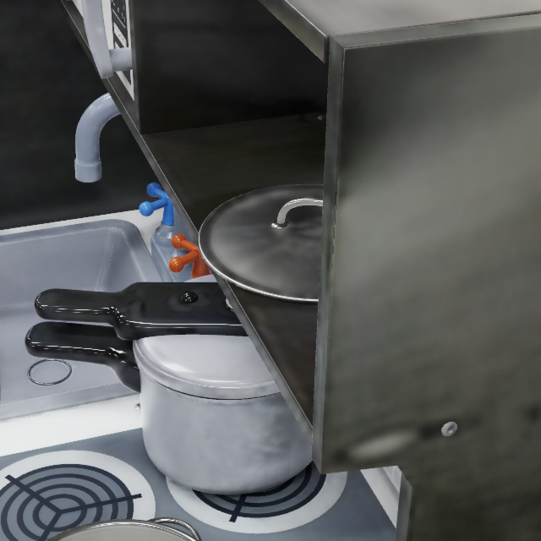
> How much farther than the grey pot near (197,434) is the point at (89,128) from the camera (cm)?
15.7
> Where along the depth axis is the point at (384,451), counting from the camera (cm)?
45.0
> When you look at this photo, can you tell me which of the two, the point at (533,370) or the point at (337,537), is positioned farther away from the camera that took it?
point at (337,537)
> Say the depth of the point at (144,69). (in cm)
66.7
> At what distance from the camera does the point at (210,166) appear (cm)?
65.1
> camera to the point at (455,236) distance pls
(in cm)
40.8
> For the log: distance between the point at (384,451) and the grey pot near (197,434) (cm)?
25.9
